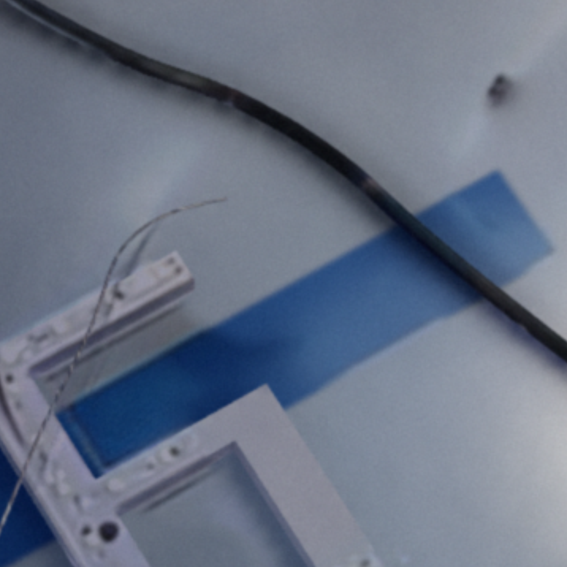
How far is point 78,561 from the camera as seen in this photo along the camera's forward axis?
2.671 feet

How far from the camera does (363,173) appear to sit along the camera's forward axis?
0.863 meters

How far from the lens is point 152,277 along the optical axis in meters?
0.846

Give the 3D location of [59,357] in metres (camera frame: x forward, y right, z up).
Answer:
(0.838, -0.060, -0.020)

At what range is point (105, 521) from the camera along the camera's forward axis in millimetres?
819

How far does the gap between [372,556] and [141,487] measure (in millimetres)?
64

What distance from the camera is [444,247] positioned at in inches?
33.71

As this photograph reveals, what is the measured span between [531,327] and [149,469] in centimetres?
11.3

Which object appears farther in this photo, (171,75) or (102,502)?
(171,75)

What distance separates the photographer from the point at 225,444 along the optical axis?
2.718ft

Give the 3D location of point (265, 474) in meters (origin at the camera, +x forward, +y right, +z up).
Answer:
(0.826, -0.005, -0.051)

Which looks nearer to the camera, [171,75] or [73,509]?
[73,509]

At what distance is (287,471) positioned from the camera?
2.711 feet

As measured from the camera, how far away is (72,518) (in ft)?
2.685

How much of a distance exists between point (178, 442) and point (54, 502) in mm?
37

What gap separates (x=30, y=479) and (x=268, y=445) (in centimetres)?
6.4
